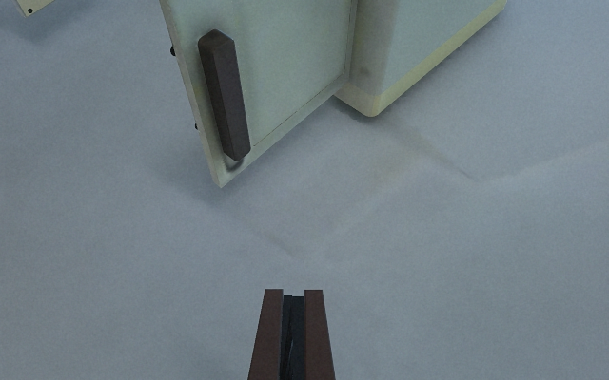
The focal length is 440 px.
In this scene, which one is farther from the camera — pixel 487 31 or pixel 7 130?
pixel 487 31

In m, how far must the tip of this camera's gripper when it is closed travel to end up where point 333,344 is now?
0.144

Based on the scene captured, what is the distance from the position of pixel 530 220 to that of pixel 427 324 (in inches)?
4.03

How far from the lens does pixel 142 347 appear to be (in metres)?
0.244

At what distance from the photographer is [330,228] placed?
285 millimetres

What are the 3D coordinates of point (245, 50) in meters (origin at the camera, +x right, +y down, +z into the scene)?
(-0.028, -0.066, 0.211)

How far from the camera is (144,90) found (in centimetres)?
35.3

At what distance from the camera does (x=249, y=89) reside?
23.1 cm

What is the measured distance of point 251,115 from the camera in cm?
24.6

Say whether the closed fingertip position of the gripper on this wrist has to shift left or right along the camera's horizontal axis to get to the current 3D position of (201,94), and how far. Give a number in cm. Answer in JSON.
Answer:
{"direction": "left", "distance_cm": 4.5}

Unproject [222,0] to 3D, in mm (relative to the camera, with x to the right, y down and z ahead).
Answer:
(-34, -77, 181)

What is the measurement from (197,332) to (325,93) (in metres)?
0.170

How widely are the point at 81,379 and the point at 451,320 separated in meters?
0.204

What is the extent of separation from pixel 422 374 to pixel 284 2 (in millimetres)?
203

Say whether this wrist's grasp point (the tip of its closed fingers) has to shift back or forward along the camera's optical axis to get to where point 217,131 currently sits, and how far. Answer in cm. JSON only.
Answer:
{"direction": "forward", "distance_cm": 11.8}

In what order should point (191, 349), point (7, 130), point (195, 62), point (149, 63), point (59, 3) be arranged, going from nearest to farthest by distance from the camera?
point (195, 62) < point (191, 349) < point (7, 130) < point (149, 63) < point (59, 3)

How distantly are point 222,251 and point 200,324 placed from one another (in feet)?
0.151

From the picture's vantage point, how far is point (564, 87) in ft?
1.169

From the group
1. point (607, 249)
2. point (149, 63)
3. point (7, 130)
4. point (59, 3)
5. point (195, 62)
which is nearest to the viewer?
point (195, 62)

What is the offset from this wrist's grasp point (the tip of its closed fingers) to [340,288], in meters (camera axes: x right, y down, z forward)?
(0.024, 0.024, 0.151)

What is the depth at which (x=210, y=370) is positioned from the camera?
238 millimetres

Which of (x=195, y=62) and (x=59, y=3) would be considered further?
(x=59, y=3)

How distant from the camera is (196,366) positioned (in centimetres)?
23.9

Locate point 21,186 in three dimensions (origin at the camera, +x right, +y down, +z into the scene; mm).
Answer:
(-193, -2, 303)

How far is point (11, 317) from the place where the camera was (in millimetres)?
253

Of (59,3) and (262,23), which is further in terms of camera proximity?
(59,3)

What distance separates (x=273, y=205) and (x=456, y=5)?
190 mm
